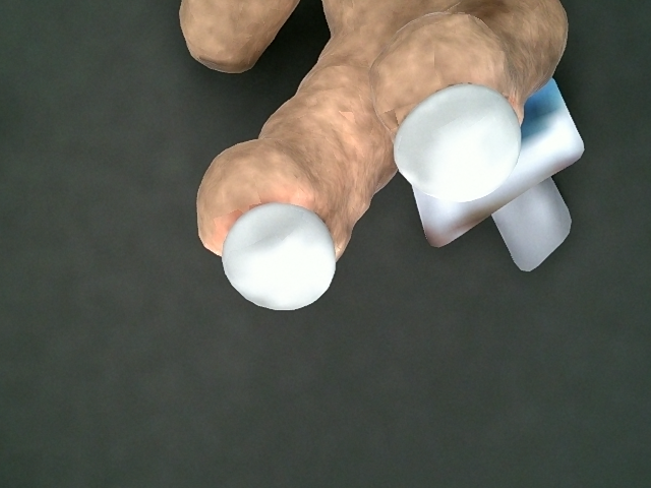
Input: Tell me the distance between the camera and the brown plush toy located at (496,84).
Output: Looks like 51.8cm.
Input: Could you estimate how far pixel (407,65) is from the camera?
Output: It's 51.6cm away.
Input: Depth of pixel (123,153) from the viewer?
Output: It's roughly 59.6cm from the lens.
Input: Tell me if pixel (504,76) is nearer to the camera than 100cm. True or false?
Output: True.
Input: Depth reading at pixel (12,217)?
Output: Approximately 59.6cm.
